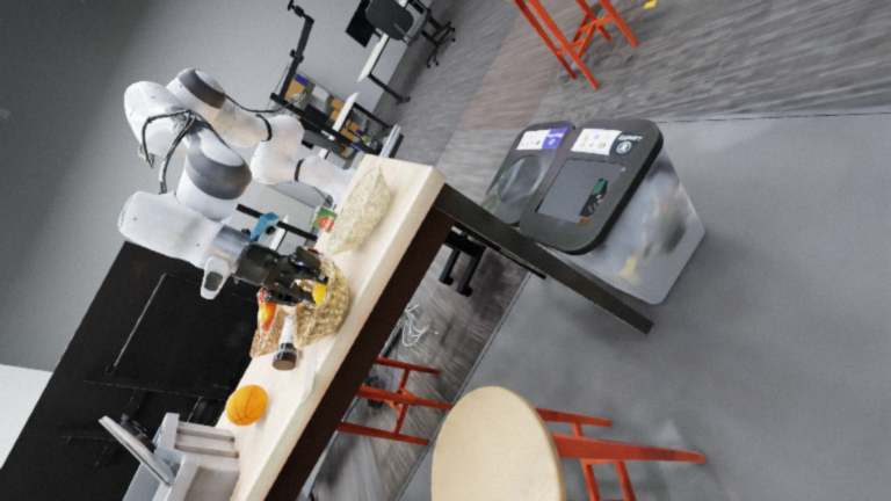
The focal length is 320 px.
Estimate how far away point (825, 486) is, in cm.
72.5
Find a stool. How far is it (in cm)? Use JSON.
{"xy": [401, 398], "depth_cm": 152.6}
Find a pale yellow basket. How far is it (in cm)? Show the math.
Location: (378, 190)
Edges: (332, 255), (384, 177)
Size in pixels = √((384 − 332)² + (255 − 177)²) = 94 px
True size ≈ 19.7 cm
Distance = focal length × true size / size in pixels = 320 × 19.7 / 94 = 67.1 cm
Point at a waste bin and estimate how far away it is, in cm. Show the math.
Location: (609, 230)
Edges: (585, 269), (663, 139)
Size in pixels = √((663 − 585)² + (269 − 139)²) = 152 px
True size ≈ 39.1 cm
Distance = focal length × true size / size in pixels = 320 × 39.1 / 152 = 82.3 cm
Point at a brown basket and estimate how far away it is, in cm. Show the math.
Location: (341, 306)
Edges: (298, 350), (340, 270)
Size in pixels = √((340 − 298)² + (350 − 270)²) = 90 px
True size ≈ 16.0 cm
Distance = focal length × true size / size in pixels = 320 × 16.0 / 90 = 56.9 cm
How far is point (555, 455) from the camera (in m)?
0.544
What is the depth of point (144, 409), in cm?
177.1
